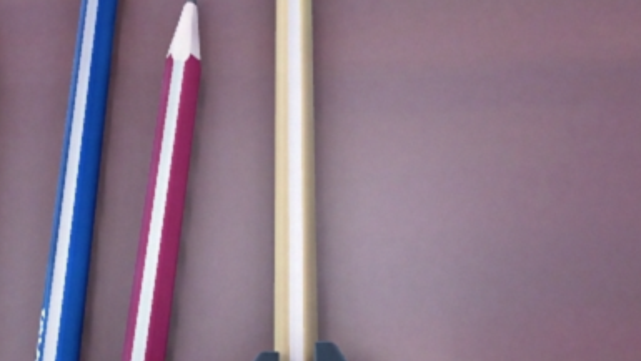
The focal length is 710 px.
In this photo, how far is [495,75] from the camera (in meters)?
0.14

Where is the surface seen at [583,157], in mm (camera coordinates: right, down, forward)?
(49, -4, 137)

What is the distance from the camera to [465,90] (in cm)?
14.1

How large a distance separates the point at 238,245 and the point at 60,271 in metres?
0.03

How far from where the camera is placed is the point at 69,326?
4.57 inches

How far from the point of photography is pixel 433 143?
0.14m

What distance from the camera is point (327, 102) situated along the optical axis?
139 mm

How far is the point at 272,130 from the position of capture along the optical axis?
0.14 metres

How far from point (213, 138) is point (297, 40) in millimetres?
25

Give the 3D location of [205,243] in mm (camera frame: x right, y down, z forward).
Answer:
(-21, 11, 128)

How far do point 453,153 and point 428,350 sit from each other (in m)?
0.04

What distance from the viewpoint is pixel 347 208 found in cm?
13.1

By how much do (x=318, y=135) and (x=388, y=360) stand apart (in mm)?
43

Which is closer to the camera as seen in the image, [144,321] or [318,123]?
[144,321]

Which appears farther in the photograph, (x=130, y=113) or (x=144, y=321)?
(x=130, y=113)

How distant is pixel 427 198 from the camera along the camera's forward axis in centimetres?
13.3
